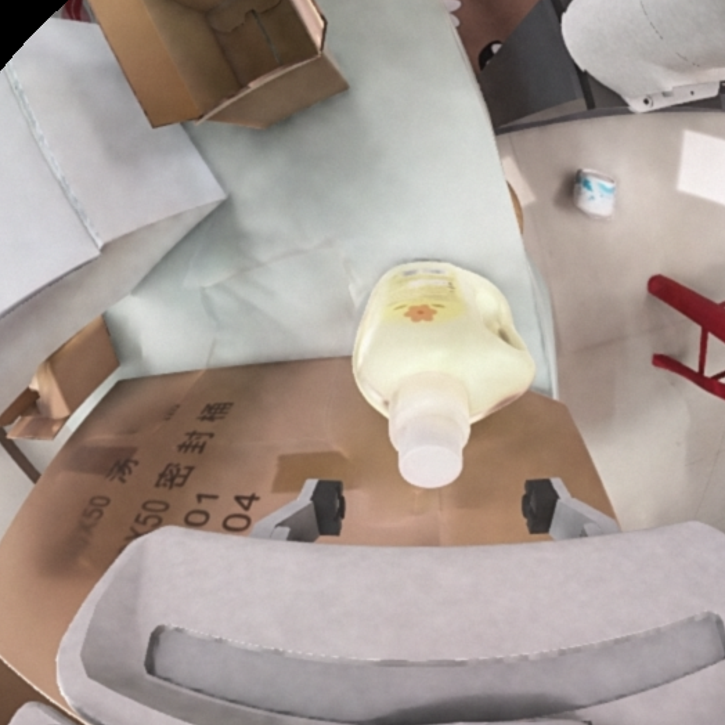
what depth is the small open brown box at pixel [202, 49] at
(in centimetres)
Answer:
approx. 27.1 cm
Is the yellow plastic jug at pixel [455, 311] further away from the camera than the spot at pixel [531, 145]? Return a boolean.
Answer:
false
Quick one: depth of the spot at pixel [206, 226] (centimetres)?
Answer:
approx. 43.7 cm
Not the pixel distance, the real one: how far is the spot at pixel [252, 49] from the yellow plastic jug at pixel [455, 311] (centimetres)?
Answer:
approx. 39.3 cm
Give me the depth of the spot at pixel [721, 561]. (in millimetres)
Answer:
approx. 58 mm
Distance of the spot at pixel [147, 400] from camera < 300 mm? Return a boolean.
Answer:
false
